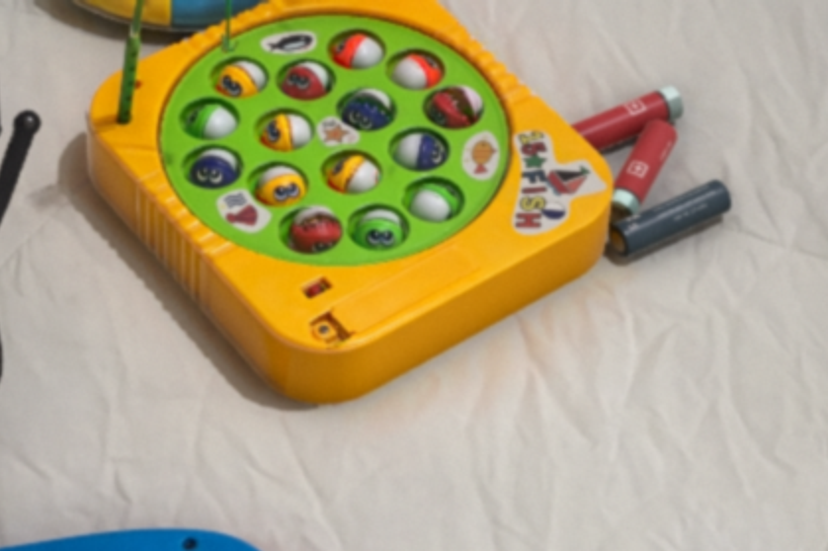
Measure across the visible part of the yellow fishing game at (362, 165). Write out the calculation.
Actual span ≈ 16.2 cm
Opposite edges: (170, 272), (519, 79)
Apparent span = √((519 − 170)² + (272 − 79)²) = 399 px
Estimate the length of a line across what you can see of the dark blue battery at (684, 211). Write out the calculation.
Actual span ≈ 5.1 cm
Opposite edges: (610, 244), (728, 192)
Apparent span = √((728 − 610)² + (244 − 192)²) = 129 px
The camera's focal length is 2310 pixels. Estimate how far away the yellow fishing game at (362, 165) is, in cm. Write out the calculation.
Distance = focal length × actual span / apparent span = 2310 × 16.2 / 399 = 93.8 cm
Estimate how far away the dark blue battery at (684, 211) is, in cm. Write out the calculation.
Distance = focal length × actual span / apparent span = 2310 × 5.1 / 129 = 91.3 cm
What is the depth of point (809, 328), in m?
0.88
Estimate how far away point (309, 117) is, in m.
0.91
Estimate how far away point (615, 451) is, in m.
0.85
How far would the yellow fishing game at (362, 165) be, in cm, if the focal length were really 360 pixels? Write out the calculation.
Distance = focal length × actual span / apparent span = 360 × 16.2 / 399 = 14.6 cm
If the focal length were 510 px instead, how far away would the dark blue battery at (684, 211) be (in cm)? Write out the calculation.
Distance = focal length × actual span / apparent span = 510 × 5.1 / 129 = 20.2 cm
